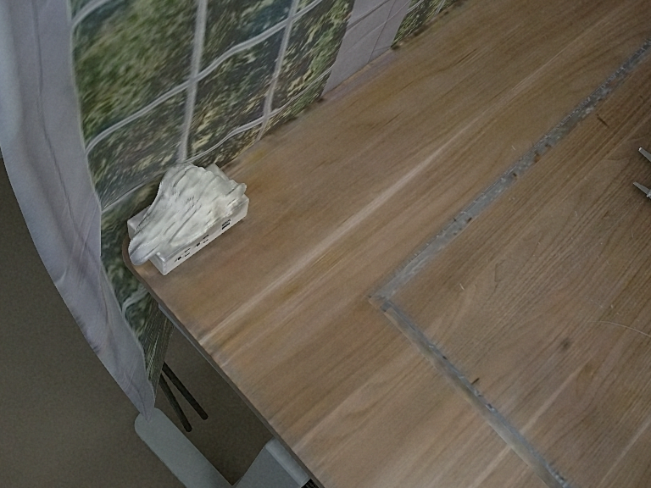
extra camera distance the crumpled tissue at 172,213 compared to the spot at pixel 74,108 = 30.0 cm
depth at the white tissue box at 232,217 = 93.8 cm
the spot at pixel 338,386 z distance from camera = 90.4 cm
